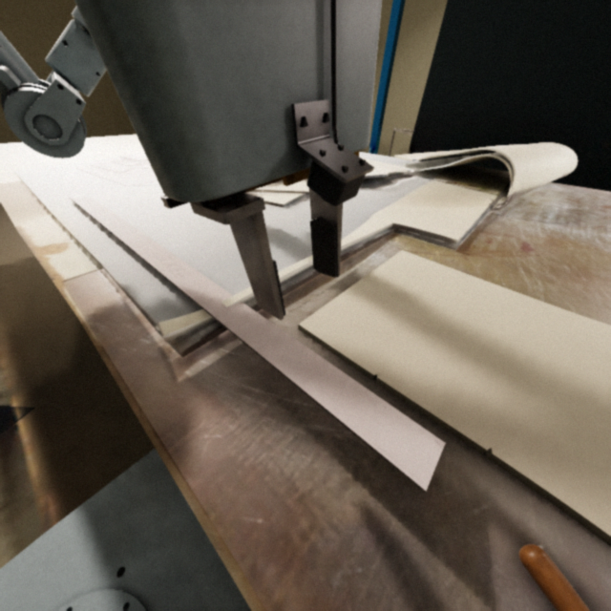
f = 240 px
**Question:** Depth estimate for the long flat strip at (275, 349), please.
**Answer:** About 25.5 centimetres

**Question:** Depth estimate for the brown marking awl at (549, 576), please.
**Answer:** About 14.9 centimetres

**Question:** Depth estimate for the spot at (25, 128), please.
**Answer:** About 27.7 centimetres

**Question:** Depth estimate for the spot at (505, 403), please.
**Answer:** About 23.9 centimetres

